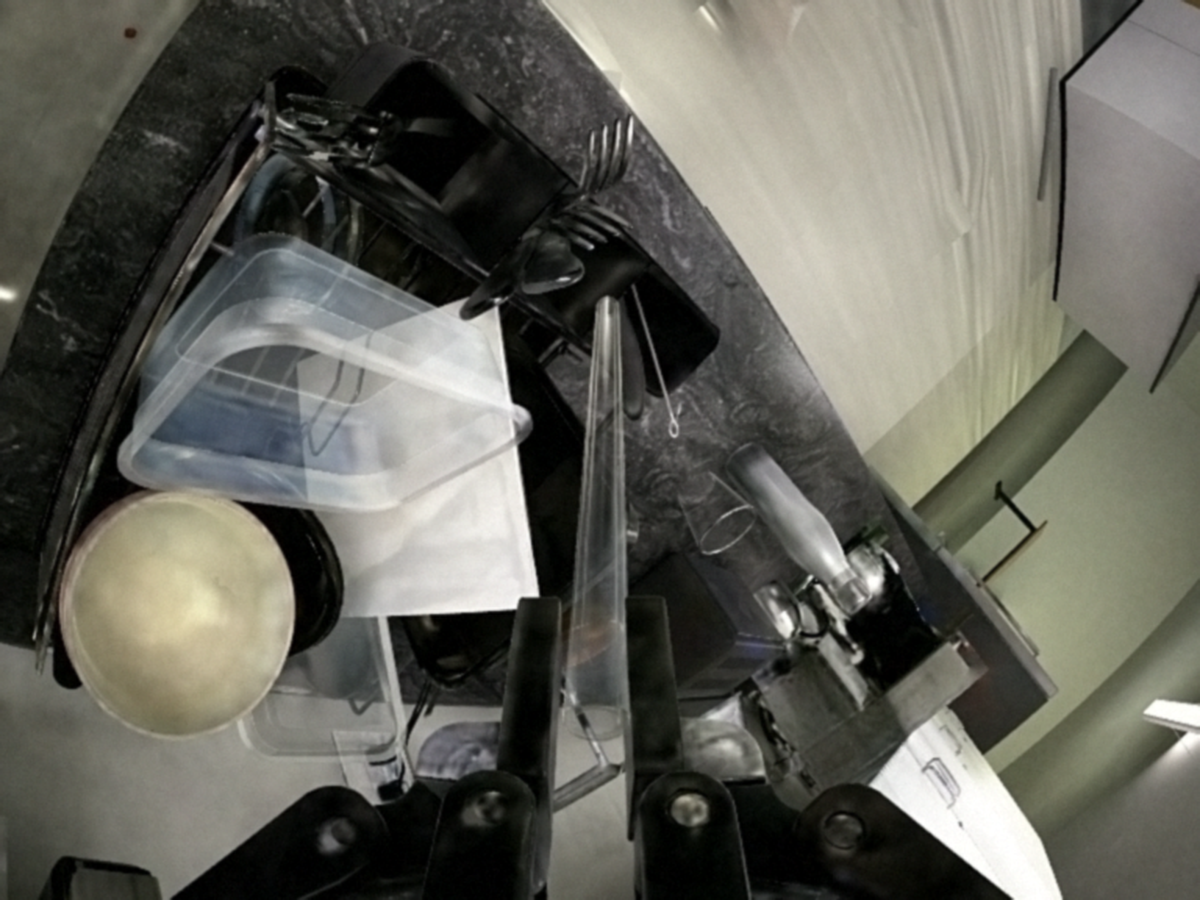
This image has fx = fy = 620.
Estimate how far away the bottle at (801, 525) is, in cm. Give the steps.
Real size ≈ 6.3 cm
Edge pixels: (780, 545), (818, 511)
Size in pixels = √((818 - 780)² + (545 - 511)²) = 51 px
Distance = focal length · real size / size in pixels = 620 · 6.3 / 51 = 76.6 cm
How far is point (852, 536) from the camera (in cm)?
134.3
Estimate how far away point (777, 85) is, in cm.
138.6
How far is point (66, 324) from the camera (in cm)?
30.3
